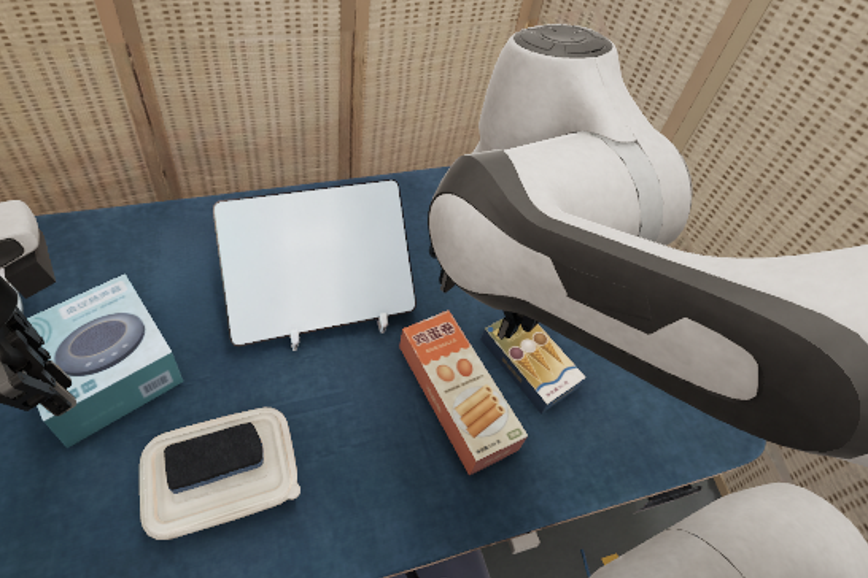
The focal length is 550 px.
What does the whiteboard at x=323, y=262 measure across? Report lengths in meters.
0.298 meters.
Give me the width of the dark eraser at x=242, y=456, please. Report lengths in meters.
0.056 meters.
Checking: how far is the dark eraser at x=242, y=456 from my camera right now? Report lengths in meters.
0.692 meters.
